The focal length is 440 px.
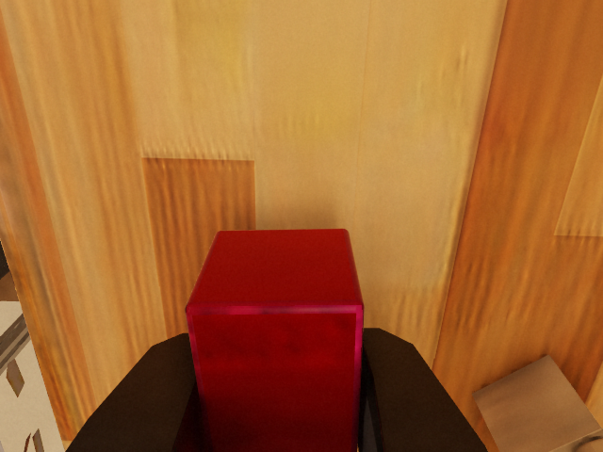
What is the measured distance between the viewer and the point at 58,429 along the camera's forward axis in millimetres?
169

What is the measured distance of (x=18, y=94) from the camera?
114mm

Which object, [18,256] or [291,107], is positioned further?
[18,256]

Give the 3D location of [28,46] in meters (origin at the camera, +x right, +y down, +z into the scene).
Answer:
(-0.068, -0.045, 0.109)

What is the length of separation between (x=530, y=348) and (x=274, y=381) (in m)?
0.110

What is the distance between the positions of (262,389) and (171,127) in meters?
0.073

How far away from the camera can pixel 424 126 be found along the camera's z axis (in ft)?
0.384

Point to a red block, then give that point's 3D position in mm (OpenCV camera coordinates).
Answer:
(260, 301), at (-7, 12, 72)

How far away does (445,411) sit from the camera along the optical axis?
0.243 feet

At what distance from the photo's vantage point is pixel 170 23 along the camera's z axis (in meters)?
0.107

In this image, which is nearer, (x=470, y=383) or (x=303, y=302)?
(x=303, y=302)

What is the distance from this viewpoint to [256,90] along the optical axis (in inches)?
4.47

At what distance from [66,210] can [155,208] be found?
0.026 m

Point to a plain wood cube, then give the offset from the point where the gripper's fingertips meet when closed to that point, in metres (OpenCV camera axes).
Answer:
(551,402), offset (0.082, 0.022, 0.035)

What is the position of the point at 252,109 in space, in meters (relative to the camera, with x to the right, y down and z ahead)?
(-0.013, -0.031, 0.116)

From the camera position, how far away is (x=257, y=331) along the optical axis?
0.239 ft

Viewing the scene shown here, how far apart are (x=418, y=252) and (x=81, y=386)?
0.420 ft

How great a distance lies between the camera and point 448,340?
0.486ft
